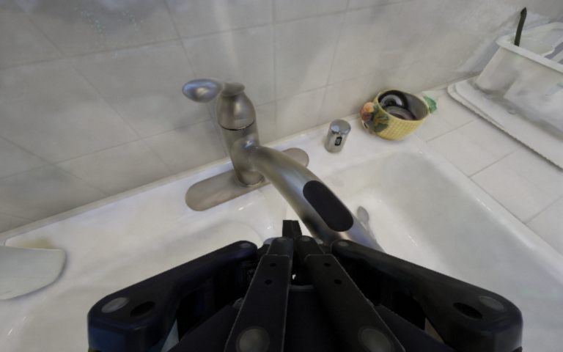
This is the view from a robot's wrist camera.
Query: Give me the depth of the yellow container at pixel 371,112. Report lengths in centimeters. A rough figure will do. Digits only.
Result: 40
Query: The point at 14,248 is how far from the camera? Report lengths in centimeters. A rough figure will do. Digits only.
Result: 23
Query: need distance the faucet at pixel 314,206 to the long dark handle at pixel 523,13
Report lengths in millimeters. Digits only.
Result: 753
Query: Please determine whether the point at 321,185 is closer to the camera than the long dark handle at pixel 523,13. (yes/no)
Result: yes
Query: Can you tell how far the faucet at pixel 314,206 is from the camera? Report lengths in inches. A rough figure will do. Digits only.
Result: 5
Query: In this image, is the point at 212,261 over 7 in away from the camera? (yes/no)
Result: no
